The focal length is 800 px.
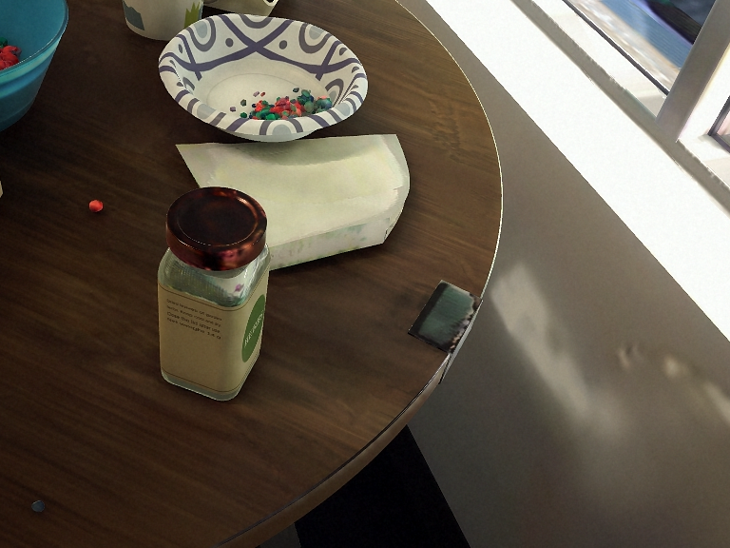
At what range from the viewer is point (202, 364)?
38.8 cm

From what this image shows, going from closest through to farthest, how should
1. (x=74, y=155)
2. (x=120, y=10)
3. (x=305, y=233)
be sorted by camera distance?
(x=305, y=233)
(x=74, y=155)
(x=120, y=10)

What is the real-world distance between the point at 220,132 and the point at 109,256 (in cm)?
14.2

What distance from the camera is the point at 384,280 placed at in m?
0.489

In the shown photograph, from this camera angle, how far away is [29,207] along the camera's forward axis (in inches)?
18.92

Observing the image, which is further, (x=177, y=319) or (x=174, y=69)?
(x=174, y=69)

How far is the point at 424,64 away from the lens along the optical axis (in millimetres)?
673

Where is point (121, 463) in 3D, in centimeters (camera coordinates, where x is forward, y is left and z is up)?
(37.5, 11.6, -9.0)

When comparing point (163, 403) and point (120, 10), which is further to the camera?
point (120, 10)

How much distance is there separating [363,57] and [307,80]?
0.228 ft

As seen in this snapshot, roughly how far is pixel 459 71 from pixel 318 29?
131 millimetres

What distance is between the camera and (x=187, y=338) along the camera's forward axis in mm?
377

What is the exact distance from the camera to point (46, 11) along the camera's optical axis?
0.542m

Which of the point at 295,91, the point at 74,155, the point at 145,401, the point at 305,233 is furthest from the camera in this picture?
the point at 295,91

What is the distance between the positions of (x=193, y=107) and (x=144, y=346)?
178mm

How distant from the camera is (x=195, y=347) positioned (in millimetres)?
381

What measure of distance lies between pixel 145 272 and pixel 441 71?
0.329 m

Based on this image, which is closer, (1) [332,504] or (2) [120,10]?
(2) [120,10]

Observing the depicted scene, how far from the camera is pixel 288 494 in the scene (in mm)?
379

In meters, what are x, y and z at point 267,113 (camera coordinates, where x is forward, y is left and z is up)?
(0.575, 0.071, 0.116)

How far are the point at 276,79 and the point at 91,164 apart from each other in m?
0.169

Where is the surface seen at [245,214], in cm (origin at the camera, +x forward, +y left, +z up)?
(35.4, 5.3, 2.7)

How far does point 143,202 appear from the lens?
501 mm
